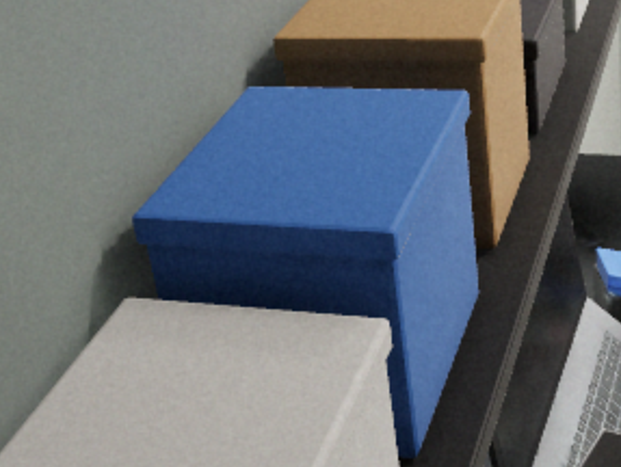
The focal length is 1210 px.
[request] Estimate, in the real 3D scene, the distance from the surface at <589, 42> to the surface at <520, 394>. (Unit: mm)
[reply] 369 millimetres.
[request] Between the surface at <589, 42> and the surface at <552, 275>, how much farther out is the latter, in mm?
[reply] 245 millimetres.
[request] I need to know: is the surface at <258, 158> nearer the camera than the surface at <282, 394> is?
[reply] Nope.
